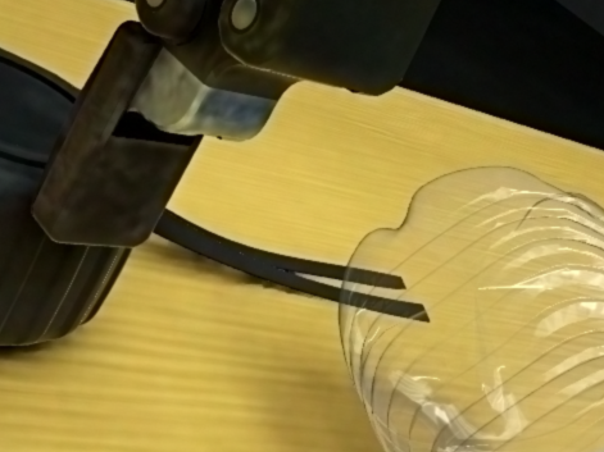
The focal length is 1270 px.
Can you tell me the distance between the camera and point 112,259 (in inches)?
9.16

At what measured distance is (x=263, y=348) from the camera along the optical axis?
291 mm

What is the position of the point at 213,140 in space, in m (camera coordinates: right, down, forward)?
(-0.027, -0.027, 0.392)

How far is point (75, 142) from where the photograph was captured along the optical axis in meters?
0.194

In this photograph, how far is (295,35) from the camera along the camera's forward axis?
0.539 ft

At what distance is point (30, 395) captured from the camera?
0.228m

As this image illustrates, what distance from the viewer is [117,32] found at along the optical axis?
0.622 feet

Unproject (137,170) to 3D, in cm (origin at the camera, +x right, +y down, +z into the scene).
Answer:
(-2.6, -0.9, 20.1)

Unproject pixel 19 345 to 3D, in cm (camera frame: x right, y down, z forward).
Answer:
(-5.2, 2.2, 23.0)

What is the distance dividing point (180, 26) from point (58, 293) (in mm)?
67

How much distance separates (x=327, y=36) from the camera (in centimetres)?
16.8

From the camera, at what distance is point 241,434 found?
0.254m

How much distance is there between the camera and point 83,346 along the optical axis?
252mm
